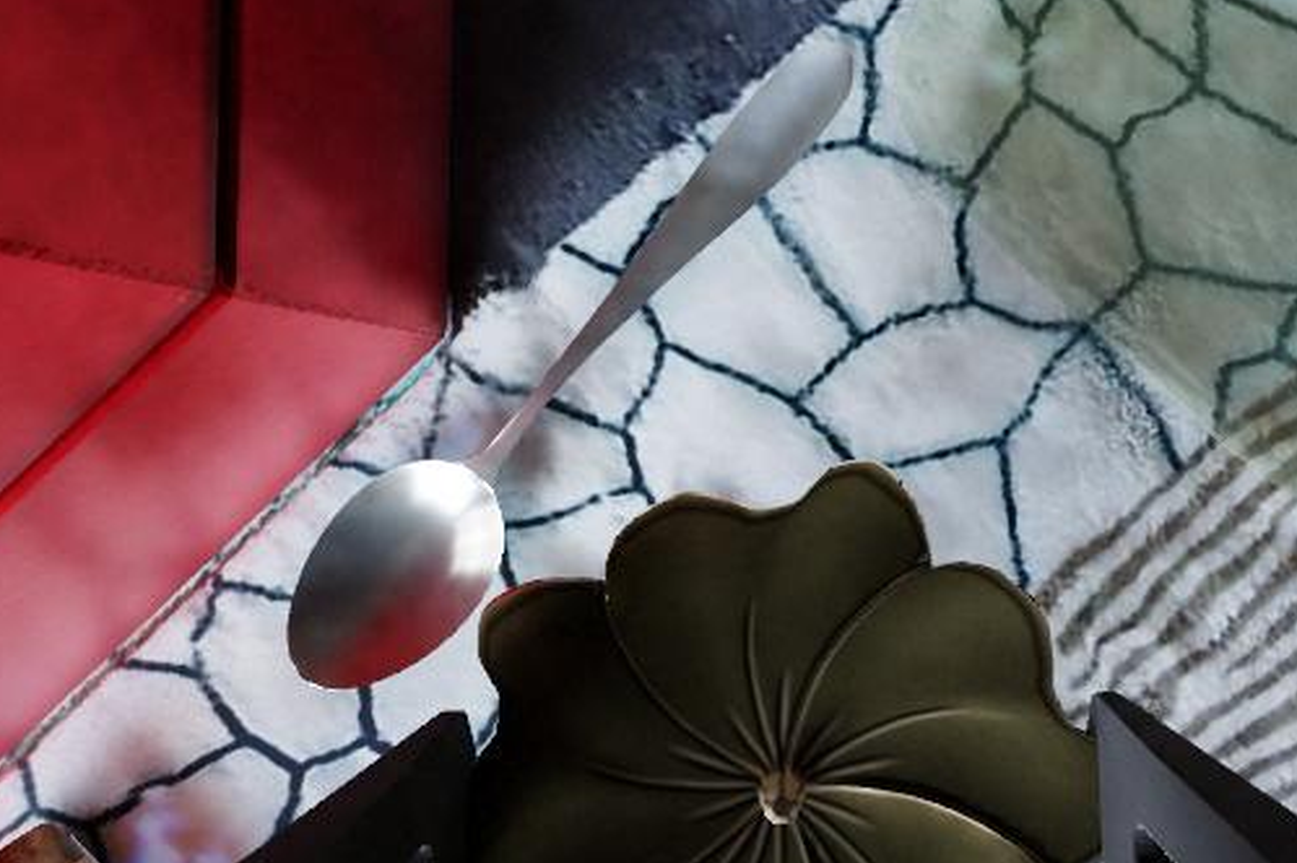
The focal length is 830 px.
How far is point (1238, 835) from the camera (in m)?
0.070
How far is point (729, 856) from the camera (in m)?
0.105
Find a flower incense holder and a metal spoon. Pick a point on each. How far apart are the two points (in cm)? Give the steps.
Flower incense holder: at (747, 708), depth ≈ 10.6 cm
Metal spoon: at (393, 575), depth ≈ 13.3 cm
Gap across the image ≈ 5.9 cm
Depth gap = 13.3 − 10.6 = 2.7 cm
Straight-line distance = √(gap across the image² + depth gap²) = √(5.9² + 2.7²) = 6.5 cm
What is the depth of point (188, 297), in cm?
7.7
